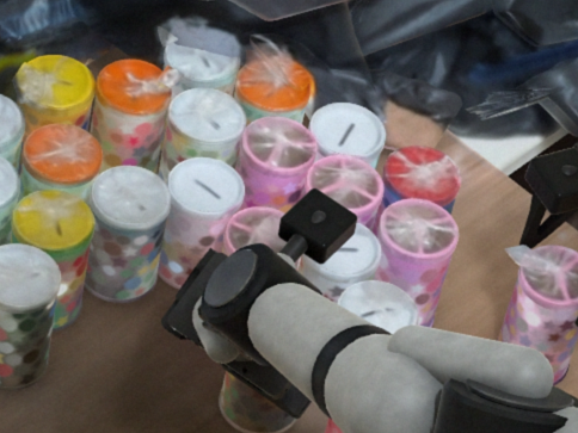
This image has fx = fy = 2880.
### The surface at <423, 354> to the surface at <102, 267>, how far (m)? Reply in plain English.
Close to 0.59 meters.

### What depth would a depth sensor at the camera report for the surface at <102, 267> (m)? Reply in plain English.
2.23 meters or so.

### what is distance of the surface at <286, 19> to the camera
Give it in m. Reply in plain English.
Close to 2.31 meters.

